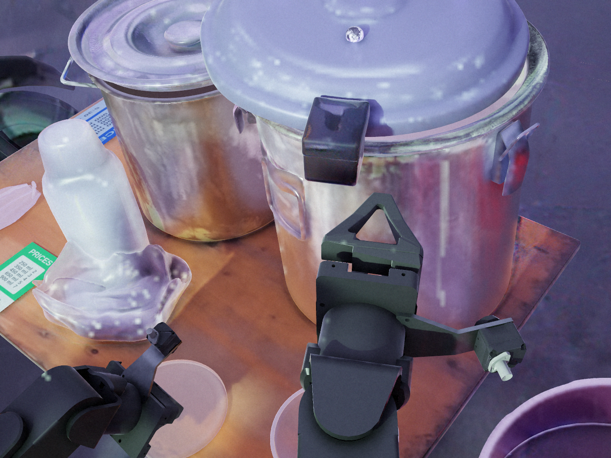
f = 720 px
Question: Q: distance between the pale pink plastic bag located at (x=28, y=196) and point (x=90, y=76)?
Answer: approximately 328 millimetres

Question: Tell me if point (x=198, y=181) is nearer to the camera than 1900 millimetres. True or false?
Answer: true

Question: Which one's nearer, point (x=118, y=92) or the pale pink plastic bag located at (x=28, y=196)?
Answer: point (x=118, y=92)

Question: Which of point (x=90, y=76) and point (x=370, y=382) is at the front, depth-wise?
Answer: point (x=370, y=382)

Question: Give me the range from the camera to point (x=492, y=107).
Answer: approximately 937 millimetres

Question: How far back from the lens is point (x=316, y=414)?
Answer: approximately 408 millimetres

